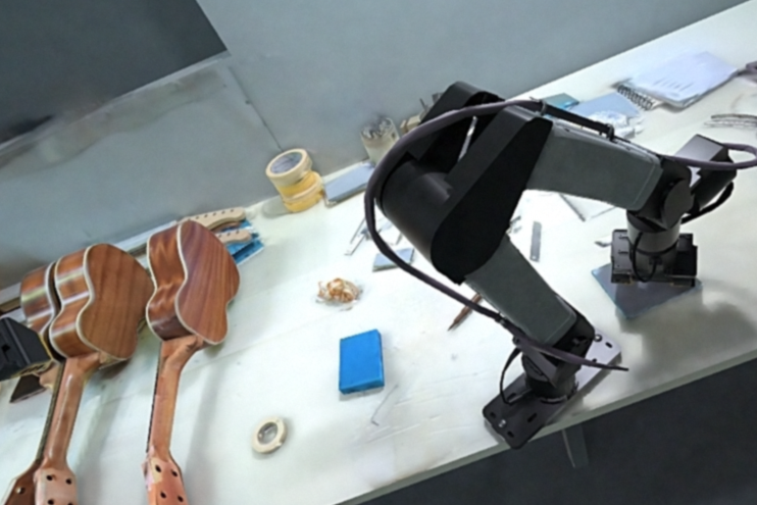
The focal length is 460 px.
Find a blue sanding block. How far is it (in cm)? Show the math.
Position in the image: (363, 358)
Edge pixels: (339, 363), (382, 360)
Span in the image = √((382 − 339)² + (363 − 360)²) = 43 px
Physical span ≈ 7.1 cm
Distance = focal length × physical span ÷ span in the image = 460 × 7.1 ÷ 43 = 76.0 cm
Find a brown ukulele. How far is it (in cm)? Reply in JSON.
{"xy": [191, 322], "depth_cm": 79.1}
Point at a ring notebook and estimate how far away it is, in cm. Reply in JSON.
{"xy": [710, 70], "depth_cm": 95.0}
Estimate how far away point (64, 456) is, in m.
0.758
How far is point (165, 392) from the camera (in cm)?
74.2
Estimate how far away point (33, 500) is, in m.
0.726
